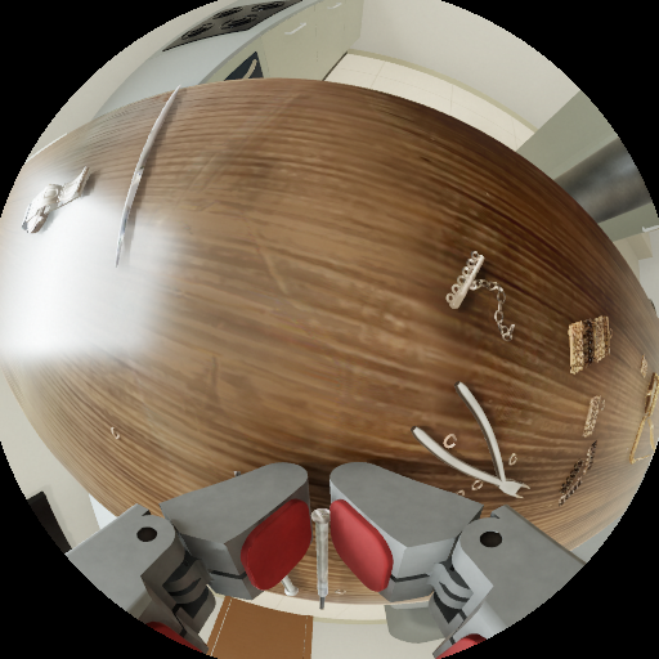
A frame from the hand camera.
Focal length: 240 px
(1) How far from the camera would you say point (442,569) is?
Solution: approx. 3.4 cm
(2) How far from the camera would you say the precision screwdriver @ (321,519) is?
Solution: approx. 7.1 cm
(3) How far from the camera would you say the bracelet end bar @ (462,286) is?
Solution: approx. 8.1 cm
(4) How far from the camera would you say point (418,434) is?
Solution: approx. 8.0 cm
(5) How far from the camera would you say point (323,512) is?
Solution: approx. 7.5 cm
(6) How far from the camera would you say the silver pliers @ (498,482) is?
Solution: approx. 8.0 cm
